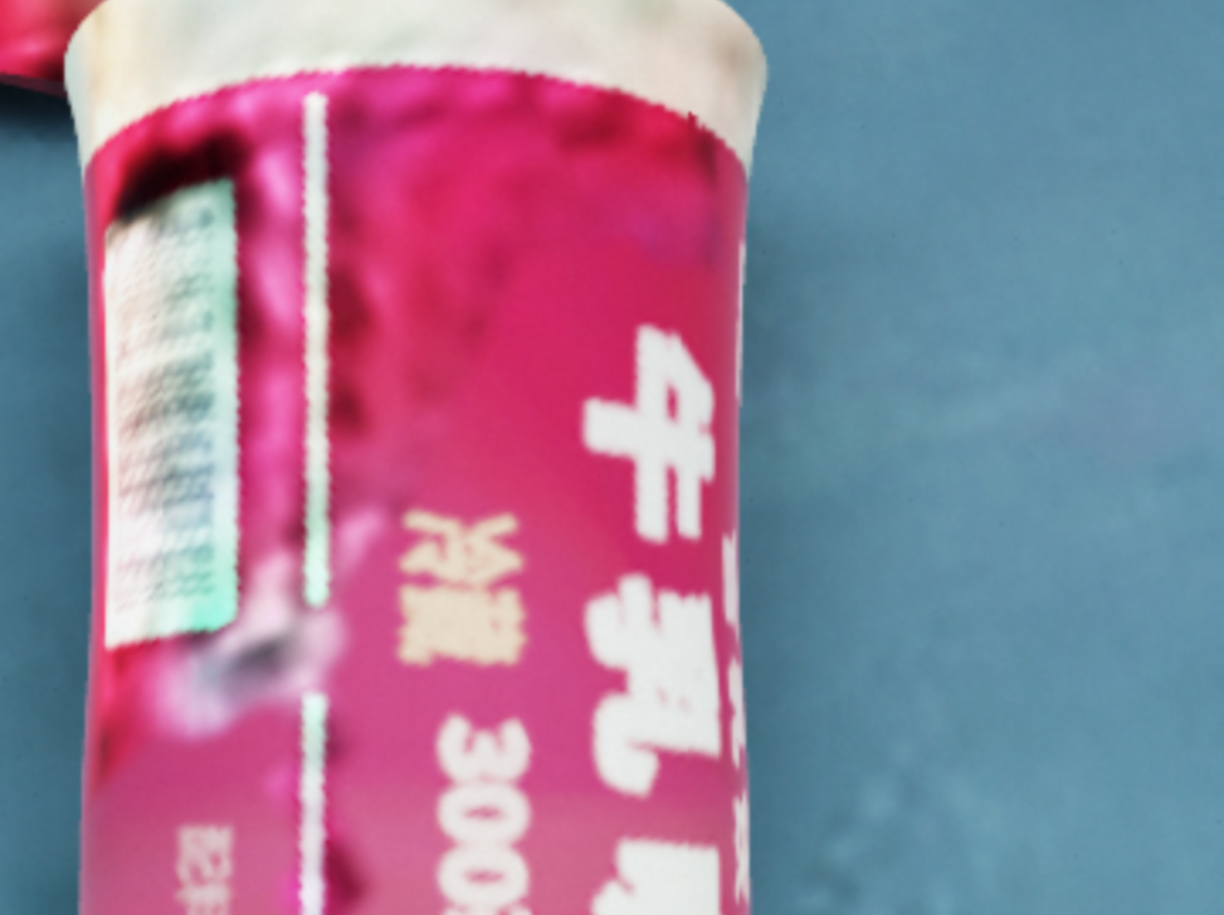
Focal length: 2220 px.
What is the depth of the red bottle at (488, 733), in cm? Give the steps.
Real size ≈ 4.9 cm
Opposite edges: (84, 733), (745, 733)
Size in the image = 745 − 84 = 661 px
Distance = focal length × real size / size in the image = 2220 × 4.9 / 661 = 16.5 cm
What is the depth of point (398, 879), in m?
0.150
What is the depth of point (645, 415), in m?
0.161
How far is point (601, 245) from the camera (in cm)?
16.0
